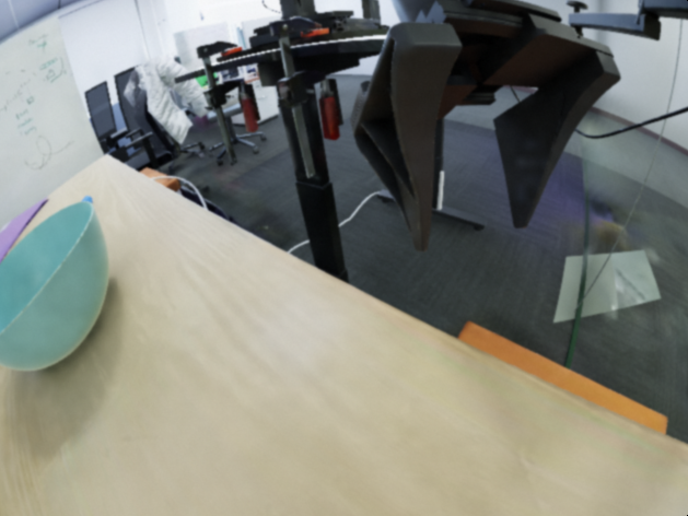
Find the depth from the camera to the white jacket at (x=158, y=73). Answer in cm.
125.9

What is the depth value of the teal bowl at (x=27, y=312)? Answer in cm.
10.3

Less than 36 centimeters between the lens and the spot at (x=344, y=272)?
No.

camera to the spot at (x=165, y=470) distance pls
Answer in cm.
10.4

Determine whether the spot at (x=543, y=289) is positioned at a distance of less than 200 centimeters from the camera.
Yes.

